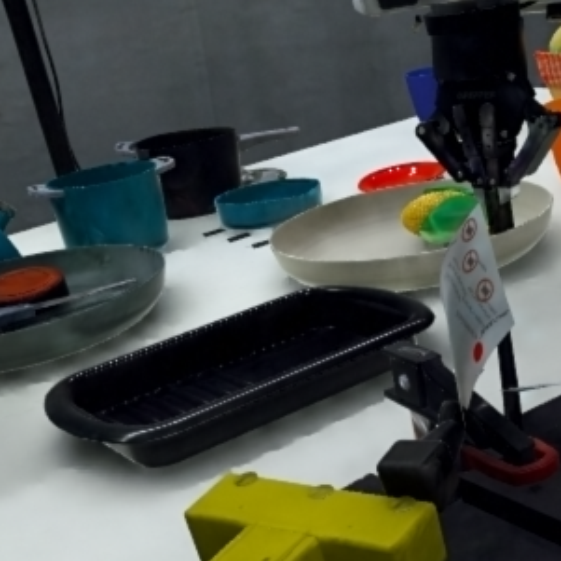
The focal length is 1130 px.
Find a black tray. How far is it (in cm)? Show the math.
Position in the image: (150, 386)
Edges: (77, 436), (426, 306)
Size in the image = √((426 − 77)² + (436 − 306)²) = 372 px
True size ≈ 24.2 cm
Depth = focal length × true size ÷ size in the image = 1130 × 24.2 ÷ 372 = 73.5 cm
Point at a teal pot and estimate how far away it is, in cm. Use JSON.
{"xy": [107, 213], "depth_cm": 111.4}
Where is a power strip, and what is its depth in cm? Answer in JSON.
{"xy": [293, 558], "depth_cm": 42.1}
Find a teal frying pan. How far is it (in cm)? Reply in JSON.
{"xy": [273, 209], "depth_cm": 116.7}
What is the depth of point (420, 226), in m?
0.994
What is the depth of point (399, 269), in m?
0.875
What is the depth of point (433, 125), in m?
0.900
